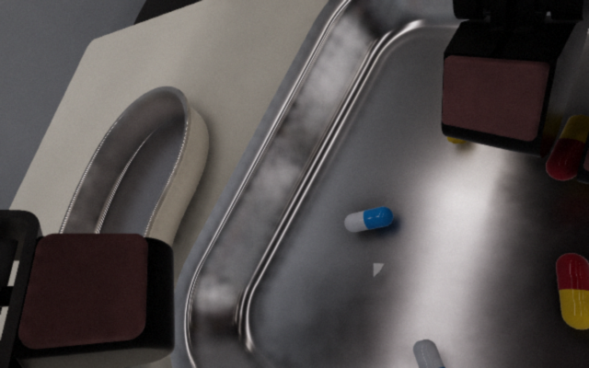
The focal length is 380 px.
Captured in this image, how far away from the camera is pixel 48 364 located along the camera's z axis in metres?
0.071

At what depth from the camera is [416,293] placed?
131 mm

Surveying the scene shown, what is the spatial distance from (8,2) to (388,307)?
1493 mm

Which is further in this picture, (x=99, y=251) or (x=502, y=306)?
(x=502, y=306)

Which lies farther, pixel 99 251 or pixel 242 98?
pixel 242 98

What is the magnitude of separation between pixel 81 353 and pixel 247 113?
0.568 feet

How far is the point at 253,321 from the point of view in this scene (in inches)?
6.63

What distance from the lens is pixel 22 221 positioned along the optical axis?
0.262 ft

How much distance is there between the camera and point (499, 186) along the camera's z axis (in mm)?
127

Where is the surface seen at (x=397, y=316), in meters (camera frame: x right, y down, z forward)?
(0.036, 0.046, 0.132)

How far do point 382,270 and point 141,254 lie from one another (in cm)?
9.1

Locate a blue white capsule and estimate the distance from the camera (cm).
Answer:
[377, 214], 14.1 cm

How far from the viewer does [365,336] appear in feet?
0.448

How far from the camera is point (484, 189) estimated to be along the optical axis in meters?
0.130

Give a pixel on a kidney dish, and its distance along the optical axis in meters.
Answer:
(136,184), 0.273 meters

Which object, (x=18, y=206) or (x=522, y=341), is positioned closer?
(x=522, y=341)

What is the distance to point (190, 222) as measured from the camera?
0.731 ft

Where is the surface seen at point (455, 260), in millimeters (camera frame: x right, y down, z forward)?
(54, 26, 127)

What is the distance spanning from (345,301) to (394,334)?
22mm
